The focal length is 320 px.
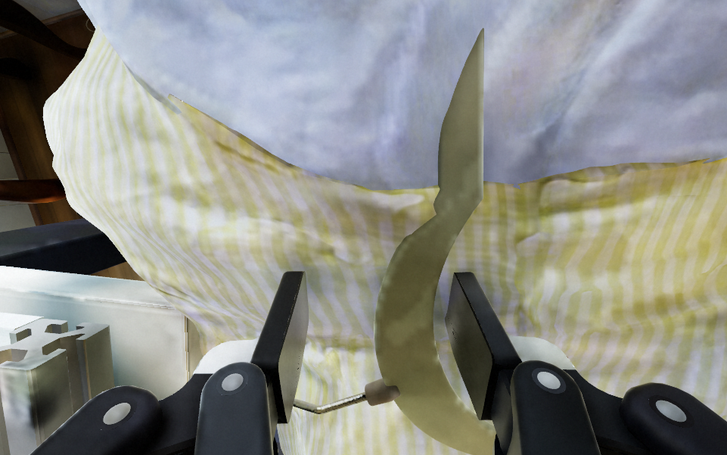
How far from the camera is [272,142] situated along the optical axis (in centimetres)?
8.0

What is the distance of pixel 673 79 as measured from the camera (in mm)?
76

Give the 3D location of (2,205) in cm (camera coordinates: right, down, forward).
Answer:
(-107.9, -6.7, 95.2)

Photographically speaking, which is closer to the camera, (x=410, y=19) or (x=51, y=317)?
(x=410, y=19)

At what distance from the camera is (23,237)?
1.148 ft

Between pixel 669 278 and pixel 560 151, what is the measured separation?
0.07 m

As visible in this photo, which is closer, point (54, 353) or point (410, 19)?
point (410, 19)

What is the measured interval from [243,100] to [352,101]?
29 mm

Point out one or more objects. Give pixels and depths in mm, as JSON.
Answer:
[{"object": "coat hanger", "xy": [420, 251], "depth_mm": 96}]

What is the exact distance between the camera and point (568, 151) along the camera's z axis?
0.281 ft

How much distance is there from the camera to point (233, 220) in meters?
0.11

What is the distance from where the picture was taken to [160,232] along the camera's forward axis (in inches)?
4.29

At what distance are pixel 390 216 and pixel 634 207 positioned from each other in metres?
0.07

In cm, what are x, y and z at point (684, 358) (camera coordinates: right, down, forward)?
(13.2, 5.4, 13.7)

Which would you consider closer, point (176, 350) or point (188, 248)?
point (188, 248)

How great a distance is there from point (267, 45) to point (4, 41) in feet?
4.76

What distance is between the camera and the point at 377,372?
142mm

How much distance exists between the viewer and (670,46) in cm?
7.3
